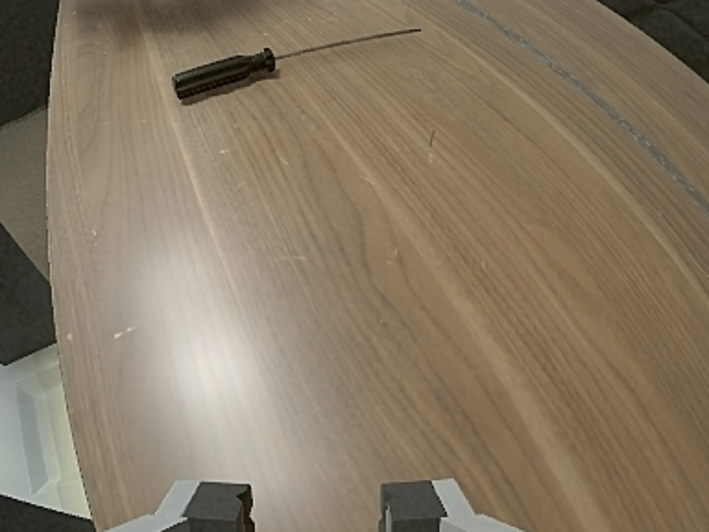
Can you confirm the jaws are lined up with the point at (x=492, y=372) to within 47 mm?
no

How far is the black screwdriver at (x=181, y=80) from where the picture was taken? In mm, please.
328 mm

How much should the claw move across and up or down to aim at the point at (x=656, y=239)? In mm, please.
238 mm right, 74 mm up

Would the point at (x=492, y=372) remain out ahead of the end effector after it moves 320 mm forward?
no

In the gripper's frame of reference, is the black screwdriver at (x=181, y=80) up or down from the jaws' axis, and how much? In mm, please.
201 mm up

